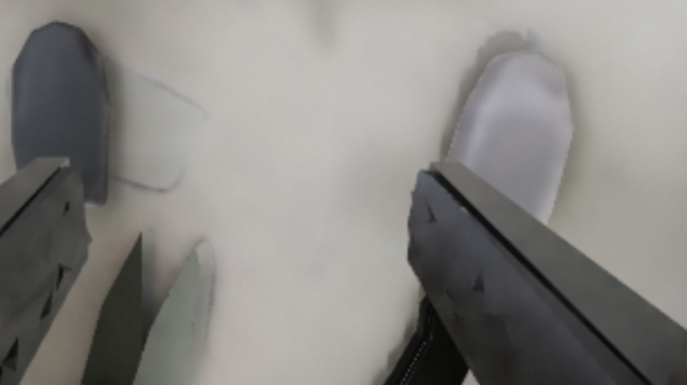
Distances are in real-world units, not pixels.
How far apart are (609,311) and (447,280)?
21 millimetres

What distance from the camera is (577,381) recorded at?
4.1 centimetres

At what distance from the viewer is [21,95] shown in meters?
0.104

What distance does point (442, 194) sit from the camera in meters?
0.065

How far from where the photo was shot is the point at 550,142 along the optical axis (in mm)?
132

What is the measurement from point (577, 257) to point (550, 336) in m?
0.011

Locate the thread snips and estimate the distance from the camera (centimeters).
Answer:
[127, 370], 12.6 centimeters

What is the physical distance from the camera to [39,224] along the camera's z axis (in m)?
0.047

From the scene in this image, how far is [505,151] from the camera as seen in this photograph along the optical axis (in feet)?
0.424

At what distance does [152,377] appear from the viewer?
12.5 cm

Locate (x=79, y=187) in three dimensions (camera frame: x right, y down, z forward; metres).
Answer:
(-0.037, -0.001, 0.059)

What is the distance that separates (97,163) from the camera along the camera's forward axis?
113mm

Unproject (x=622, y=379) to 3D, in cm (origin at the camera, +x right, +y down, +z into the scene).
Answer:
(1.8, 1.2, 3.9)

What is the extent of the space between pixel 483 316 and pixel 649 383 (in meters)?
0.017
